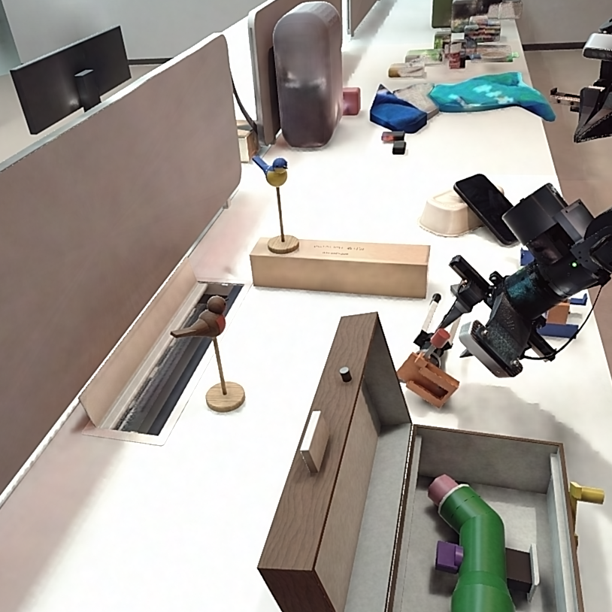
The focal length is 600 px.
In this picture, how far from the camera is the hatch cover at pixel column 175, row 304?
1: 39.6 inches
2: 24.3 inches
1: 39.6 inches
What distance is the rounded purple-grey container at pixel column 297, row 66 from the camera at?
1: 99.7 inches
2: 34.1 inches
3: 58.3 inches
3: 58.3 inches
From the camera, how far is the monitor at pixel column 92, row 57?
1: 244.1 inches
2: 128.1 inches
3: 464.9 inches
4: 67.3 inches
4: 67.3 inches
